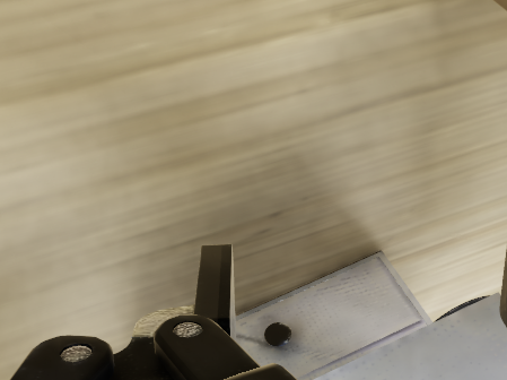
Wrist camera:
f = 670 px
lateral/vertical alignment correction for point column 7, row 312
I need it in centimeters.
left 14.8 / down 8.9
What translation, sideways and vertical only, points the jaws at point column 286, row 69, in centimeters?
left 1.3 / up 2.6
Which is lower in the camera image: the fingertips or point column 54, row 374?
point column 54, row 374
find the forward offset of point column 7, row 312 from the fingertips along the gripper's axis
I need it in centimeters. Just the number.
13.8
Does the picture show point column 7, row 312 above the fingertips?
no
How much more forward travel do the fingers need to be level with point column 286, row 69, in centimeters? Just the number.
14.4
